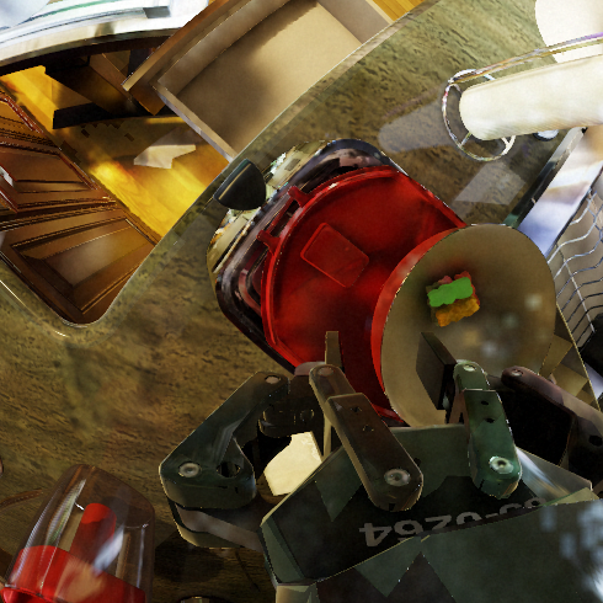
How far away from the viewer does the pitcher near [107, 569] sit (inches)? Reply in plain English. The camera sees the pitcher near [107, 569] at a depth of 11 in.
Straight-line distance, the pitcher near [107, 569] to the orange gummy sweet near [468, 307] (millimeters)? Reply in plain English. distance from the pitcher near [107, 569] to the orange gummy sweet near [468, 307] is roughly 464 mm
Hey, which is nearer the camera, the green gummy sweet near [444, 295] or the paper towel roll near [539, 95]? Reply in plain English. Out of the green gummy sweet near [444, 295] and the paper towel roll near [539, 95], closest to the camera is the green gummy sweet.
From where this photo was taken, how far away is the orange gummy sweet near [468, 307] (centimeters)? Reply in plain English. The orange gummy sweet near [468, 307] has a depth from the camera of 20 cm.
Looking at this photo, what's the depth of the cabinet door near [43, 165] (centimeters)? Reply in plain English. The distance between the lens and the cabinet door near [43, 165] is 72 cm.
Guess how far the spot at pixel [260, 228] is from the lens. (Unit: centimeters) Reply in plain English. The range from the camera to the spot at pixel [260, 228] is 20 cm.
